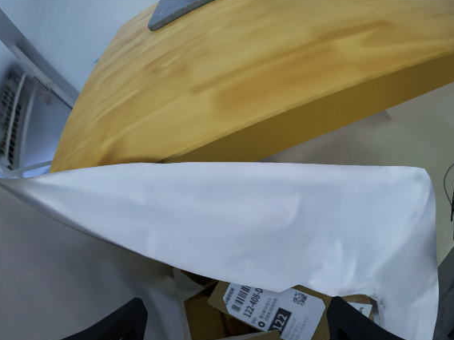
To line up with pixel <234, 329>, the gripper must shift left.
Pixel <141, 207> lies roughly 12 centimetres from the fingertips.
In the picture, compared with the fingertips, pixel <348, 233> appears higher.
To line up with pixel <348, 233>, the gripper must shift right.
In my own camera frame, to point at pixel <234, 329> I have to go down.
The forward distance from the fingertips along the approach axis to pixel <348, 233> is 14 centimetres.
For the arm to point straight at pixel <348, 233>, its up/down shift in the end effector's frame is 6 centimetres down.
